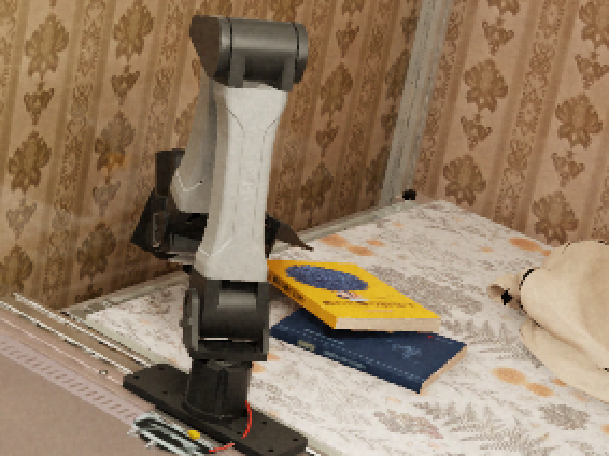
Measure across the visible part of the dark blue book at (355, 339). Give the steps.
Real size ≈ 19.0 cm
Endpoints: (286, 316), (447, 370)
Apparent size = sqrt((447 - 286)^2 + (370 - 316)^2) = 170 px
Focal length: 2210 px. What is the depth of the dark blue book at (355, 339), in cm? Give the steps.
Depth = focal length * real size / apparent size = 2210 * 19.0 / 170 = 247.0 cm
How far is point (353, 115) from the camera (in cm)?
289.1
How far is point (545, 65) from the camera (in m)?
2.842
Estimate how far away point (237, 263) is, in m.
2.205
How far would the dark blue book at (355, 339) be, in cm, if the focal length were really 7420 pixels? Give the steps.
Depth = focal length * real size / apparent size = 7420 * 19.0 / 170 = 829.3 cm
